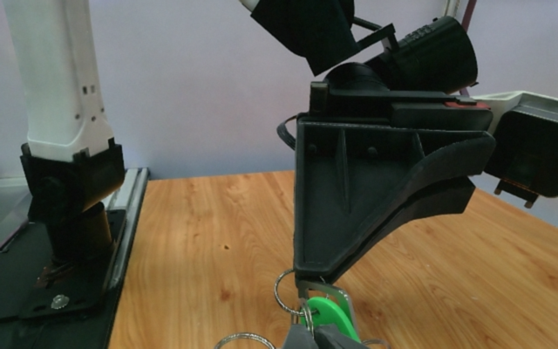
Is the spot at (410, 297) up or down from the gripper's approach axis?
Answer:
Down
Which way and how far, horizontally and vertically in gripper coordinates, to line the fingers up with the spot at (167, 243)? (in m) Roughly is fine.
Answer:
Left by 0.17 m, then down by 0.18 m
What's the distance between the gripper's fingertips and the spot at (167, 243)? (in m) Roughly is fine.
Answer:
0.38 m
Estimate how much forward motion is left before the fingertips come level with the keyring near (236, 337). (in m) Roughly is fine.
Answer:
0.01 m
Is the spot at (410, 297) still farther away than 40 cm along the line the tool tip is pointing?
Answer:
Nope
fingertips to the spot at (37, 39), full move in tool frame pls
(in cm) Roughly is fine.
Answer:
Left by 22 cm, then up by 8 cm, then forward by 21 cm
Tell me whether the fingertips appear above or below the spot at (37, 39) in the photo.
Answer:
Below
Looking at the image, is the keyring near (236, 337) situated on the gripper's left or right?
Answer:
Left
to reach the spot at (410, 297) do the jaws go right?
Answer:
Yep
